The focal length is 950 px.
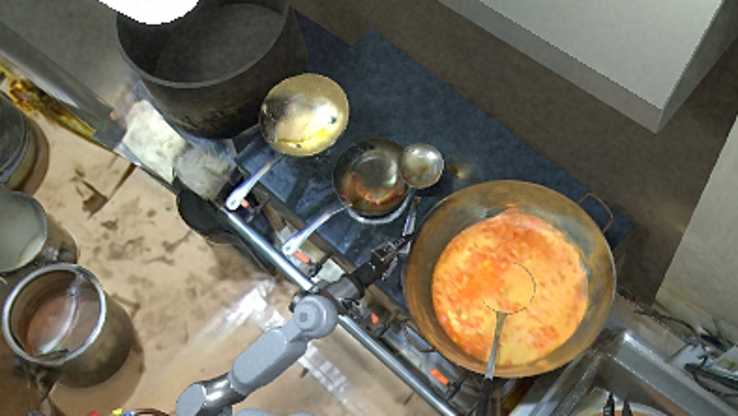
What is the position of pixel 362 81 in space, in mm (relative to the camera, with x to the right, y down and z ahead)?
(-19, -359, 2734)

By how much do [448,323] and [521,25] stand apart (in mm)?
1028

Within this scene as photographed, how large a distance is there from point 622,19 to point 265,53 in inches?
53.29

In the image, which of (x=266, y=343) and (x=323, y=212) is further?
(x=323, y=212)

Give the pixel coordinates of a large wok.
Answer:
[446, 280]

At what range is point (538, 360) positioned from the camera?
2.232 metres

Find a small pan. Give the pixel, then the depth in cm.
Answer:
(422, 167), 232.5 cm

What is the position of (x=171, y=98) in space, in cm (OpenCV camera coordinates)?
(-54.3, -30.0, 263.0)

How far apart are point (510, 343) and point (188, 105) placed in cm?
109.5

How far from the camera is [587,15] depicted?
137.9cm

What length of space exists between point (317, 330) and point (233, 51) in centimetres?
122.2

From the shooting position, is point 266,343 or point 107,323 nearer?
point 266,343

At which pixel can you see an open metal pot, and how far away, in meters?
(64, 338), 3.230 meters

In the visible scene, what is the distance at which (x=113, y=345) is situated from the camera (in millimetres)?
3200

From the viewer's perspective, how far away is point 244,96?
8.633ft

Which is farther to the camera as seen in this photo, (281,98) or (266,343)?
(281,98)

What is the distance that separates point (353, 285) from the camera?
2.072 m

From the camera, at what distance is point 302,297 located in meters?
2.060

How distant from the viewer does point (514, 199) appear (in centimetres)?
239.8

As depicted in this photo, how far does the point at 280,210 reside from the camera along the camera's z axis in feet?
9.025
